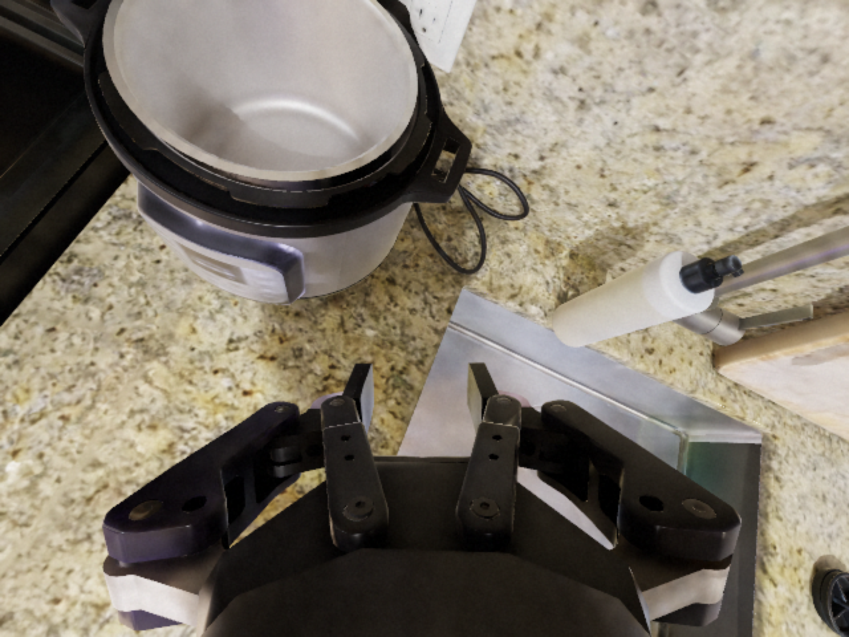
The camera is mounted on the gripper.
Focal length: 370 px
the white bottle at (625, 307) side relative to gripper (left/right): right
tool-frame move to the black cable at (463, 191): 54 millimeters to the right, 114 millimeters up, 360 millimeters forward
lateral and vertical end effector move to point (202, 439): 216 millimeters to the left, 132 millimeters down
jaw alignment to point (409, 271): 17 millimeters to the left, 14 millimeters up
